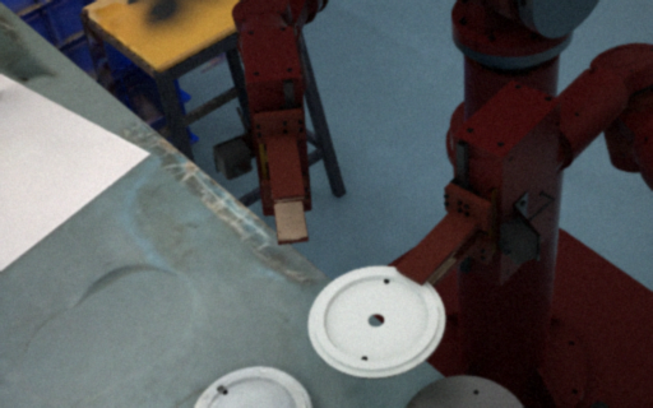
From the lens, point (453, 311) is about 4.6 feet away.
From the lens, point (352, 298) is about 2.0 feet away.
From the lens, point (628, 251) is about 5.8 feet away.
